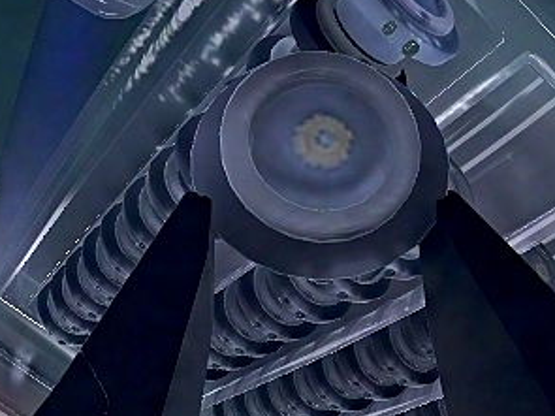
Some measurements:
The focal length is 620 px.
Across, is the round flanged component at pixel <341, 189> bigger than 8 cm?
no
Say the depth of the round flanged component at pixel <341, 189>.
about 8.8 cm
